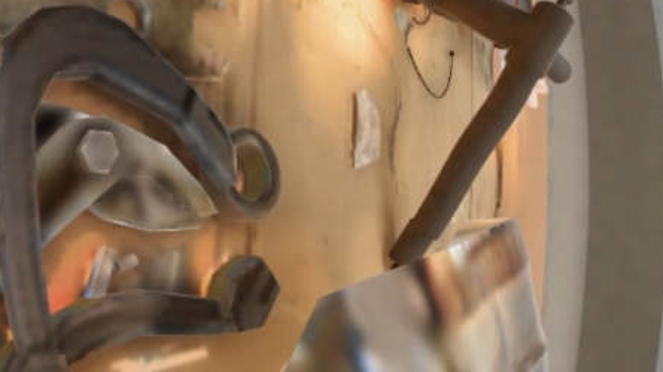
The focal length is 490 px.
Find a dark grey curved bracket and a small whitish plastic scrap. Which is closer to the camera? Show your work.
Dark grey curved bracket: at (63, 57), depth ≈ 11.5 cm
Small whitish plastic scrap: at (365, 128), depth ≈ 30.0 cm
Compare the depths: 11.5 < 30.0
Closer to the camera: dark grey curved bracket
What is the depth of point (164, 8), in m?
0.161
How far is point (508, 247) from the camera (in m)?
0.163
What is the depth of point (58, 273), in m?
0.137
